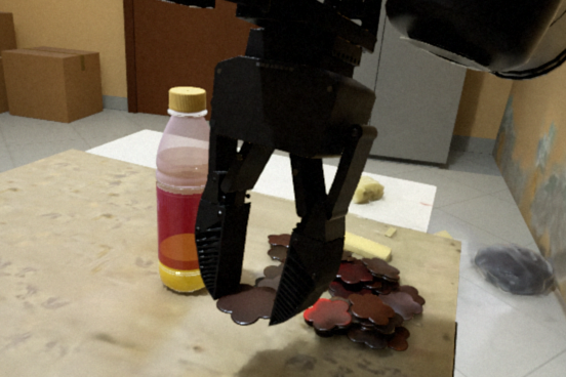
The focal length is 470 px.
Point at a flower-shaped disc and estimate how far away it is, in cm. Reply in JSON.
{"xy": [321, 315], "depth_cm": 39.9}
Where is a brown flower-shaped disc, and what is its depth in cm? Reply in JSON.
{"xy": [370, 309], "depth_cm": 40.0}
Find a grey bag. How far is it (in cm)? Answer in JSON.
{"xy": [533, 273], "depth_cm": 150.8}
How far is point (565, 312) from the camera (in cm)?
145.7
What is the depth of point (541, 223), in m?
1.863
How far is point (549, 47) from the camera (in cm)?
31.0
